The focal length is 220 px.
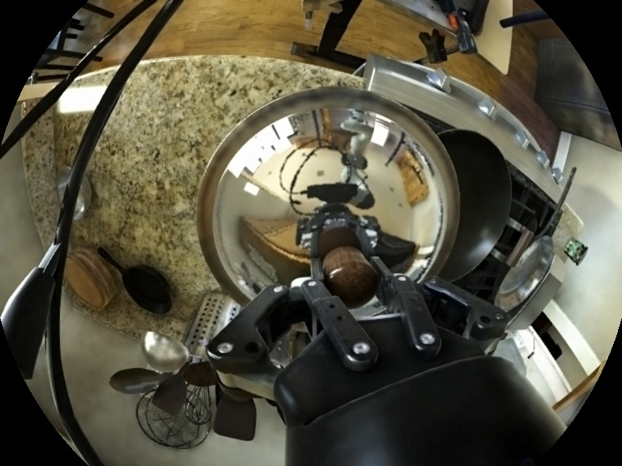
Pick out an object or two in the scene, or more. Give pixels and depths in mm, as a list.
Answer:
- serving spoon (121, 381): 220 mm
- small black skillet (148, 284): 459 mm
- round wooden board (74, 275): 350 mm
- grate (522, 201): 361 mm
- silver ladle (164, 346): 241 mm
- silver frying pan (538, 255): 427 mm

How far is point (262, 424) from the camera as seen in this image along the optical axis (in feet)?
1.19

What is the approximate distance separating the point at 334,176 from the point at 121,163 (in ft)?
1.47

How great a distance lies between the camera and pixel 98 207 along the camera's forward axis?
1.167 ft

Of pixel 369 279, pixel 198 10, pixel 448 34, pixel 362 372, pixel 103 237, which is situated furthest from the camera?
pixel 198 10

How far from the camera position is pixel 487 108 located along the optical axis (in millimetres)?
282

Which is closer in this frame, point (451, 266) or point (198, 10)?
point (451, 266)

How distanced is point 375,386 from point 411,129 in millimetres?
182

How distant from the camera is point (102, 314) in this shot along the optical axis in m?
0.42

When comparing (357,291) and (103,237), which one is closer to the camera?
(357,291)

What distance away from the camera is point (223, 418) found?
0.26 metres

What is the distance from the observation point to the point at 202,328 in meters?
0.37

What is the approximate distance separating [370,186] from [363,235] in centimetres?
3.6

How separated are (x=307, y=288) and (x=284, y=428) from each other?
1.611 ft

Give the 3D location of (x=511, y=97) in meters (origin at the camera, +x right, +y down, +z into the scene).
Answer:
(1.522, -1.030, 0.961)

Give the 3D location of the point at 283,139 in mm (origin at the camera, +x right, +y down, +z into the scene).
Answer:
(-20, -68, 151)

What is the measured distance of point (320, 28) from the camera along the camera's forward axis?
854 millimetres

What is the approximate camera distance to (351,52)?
0.93 m
